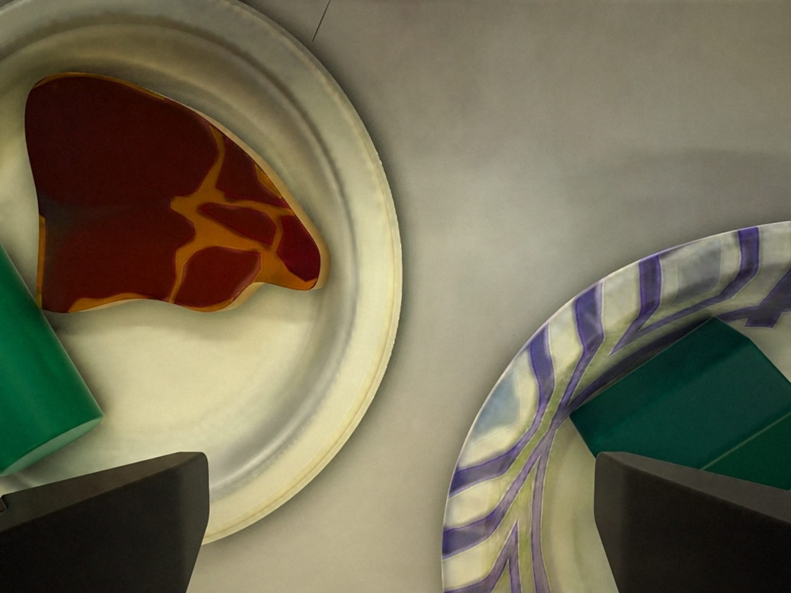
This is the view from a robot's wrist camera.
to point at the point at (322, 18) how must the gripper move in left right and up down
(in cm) Left 2.1 cm, then up 9.3 cm
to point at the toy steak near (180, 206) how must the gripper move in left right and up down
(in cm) Left 5.6 cm, then up 4.2 cm
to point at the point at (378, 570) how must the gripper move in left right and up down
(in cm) Left 0.5 cm, then down 5.6 cm
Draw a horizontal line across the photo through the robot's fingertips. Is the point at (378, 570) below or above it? Below
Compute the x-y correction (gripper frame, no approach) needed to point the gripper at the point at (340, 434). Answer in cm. Left 1.5 cm, then down 1.4 cm
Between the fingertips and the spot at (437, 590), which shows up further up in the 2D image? The fingertips
